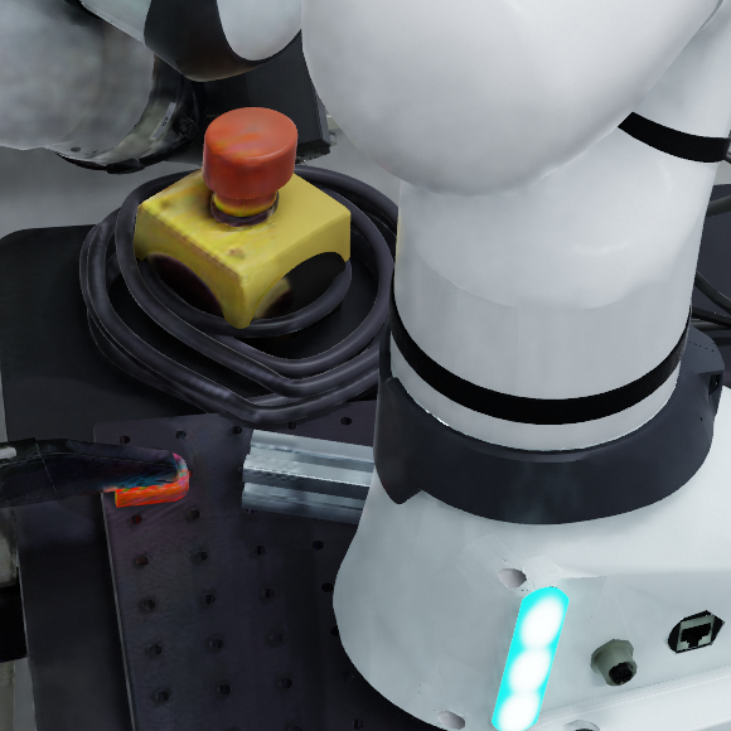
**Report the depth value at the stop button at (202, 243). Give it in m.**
approximately 1.23 m

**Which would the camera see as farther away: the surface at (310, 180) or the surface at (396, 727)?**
the surface at (310, 180)

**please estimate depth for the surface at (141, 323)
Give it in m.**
approximately 1.27 m

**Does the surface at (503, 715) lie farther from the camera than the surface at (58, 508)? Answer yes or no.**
no

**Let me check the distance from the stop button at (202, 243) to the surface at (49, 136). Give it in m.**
approximately 0.11 m

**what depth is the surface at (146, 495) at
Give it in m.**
approximately 1.16 m

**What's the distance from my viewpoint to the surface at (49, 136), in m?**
approximately 1.29 m

